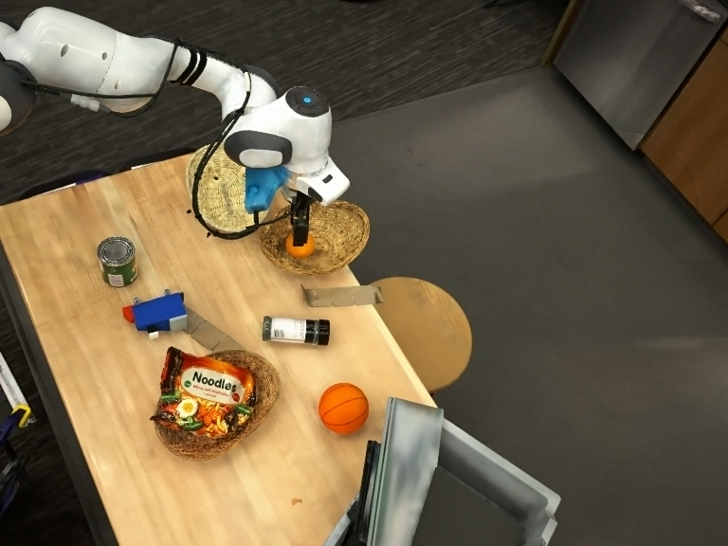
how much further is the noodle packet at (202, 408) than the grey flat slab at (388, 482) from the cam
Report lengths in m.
0.18 m
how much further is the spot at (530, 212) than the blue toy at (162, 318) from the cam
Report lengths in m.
1.73 m
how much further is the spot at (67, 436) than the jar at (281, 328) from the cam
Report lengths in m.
0.86 m
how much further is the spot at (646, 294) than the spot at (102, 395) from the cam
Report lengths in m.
1.65 m
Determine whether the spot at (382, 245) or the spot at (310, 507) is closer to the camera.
the spot at (310, 507)
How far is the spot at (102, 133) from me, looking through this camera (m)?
2.88 m
